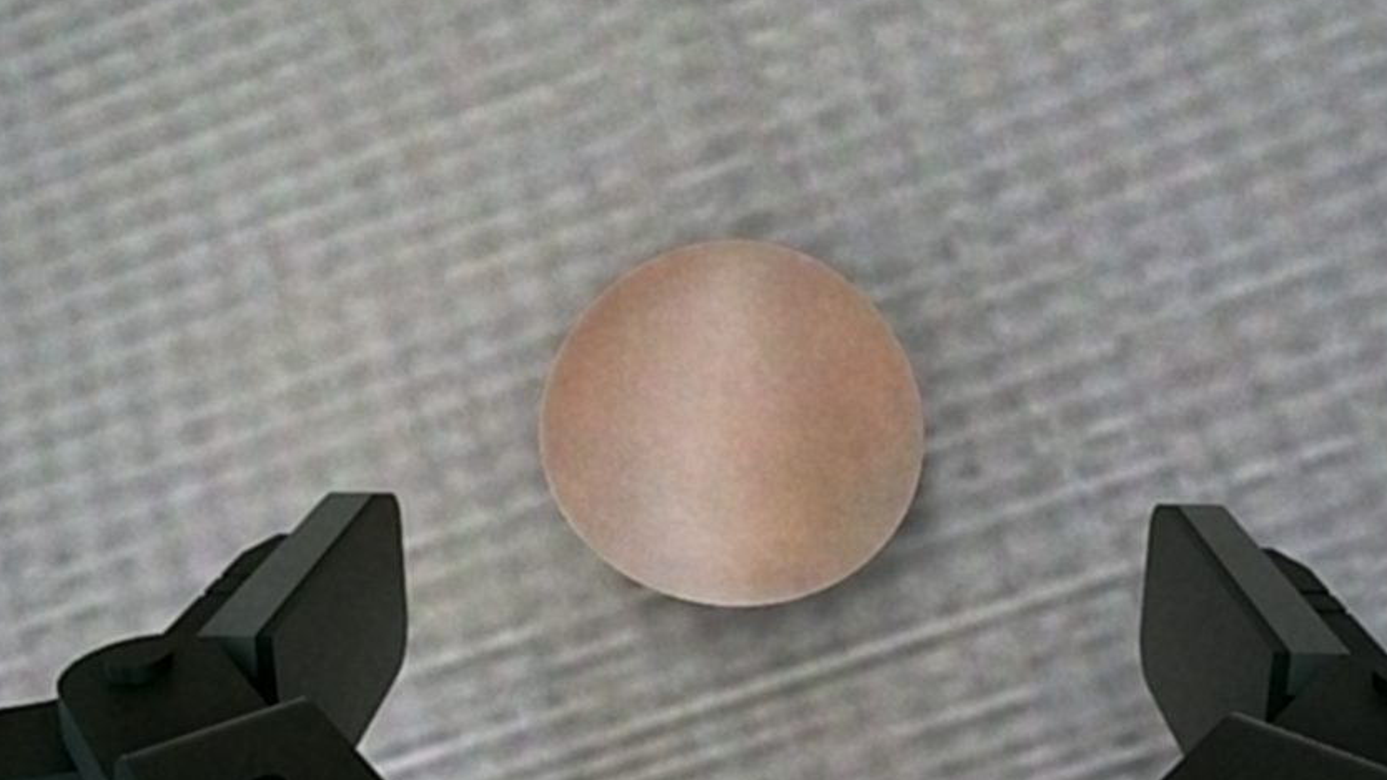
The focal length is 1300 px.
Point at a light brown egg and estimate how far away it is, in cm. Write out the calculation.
Location: (659, 394)
Edge pixels: (539, 422), (922, 422)
Size in pixels = 922 - 539 = 383 px
True size ≈ 6.0 cm
Depth = focal length · true size / size in pixels = 1300 · 6.0 / 383 = 20.4 cm
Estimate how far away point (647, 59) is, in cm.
26.5
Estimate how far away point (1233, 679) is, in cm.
11.9
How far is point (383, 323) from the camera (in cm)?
26.5
